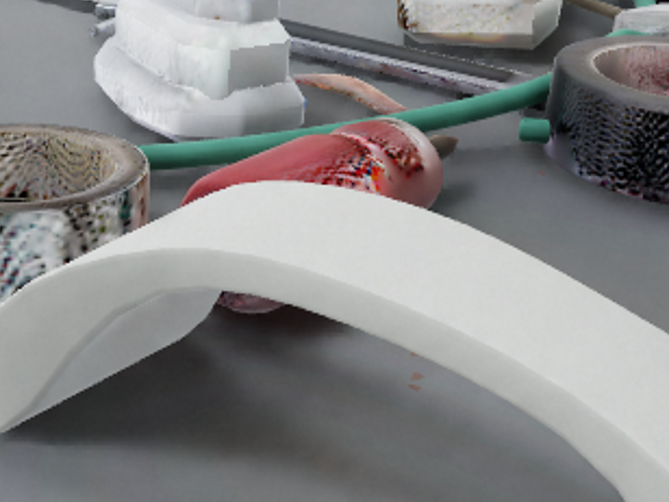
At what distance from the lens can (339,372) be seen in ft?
0.710

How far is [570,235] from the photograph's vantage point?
0.891ft

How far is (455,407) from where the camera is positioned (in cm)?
21.0

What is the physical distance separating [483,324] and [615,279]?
0.351 feet

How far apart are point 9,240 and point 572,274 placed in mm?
103

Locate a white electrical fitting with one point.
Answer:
[159, 55]

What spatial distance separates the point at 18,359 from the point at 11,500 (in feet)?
0.064

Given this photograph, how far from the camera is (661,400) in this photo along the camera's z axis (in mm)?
150

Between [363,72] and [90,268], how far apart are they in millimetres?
187

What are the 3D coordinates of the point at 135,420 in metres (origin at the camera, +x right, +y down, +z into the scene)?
(-0.029, 0.025, 0.199)

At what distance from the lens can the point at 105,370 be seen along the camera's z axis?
199mm

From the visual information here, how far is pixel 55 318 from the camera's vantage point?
0.181m

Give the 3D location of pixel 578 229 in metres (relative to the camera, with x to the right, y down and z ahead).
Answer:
(0.048, -0.004, 0.275)

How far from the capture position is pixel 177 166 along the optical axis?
27.7 centimetres

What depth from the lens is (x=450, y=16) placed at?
1.213 ft

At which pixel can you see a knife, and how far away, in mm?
(329,44), 354 mm
